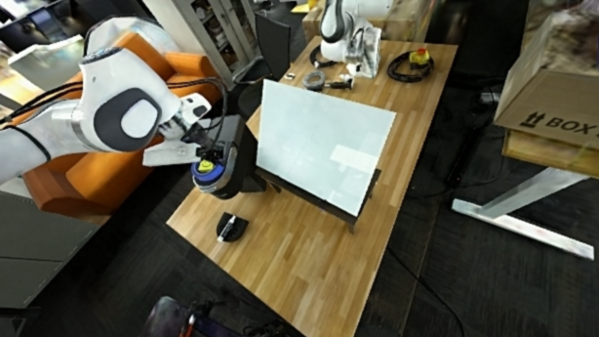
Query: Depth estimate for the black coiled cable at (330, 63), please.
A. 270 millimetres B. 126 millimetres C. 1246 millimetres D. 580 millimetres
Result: C.
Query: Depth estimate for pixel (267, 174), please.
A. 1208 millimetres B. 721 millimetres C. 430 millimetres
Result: B.
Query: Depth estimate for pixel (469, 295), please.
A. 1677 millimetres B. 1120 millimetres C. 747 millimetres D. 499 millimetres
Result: B.
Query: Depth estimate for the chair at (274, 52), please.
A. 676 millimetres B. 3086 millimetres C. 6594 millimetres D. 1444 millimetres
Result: D.
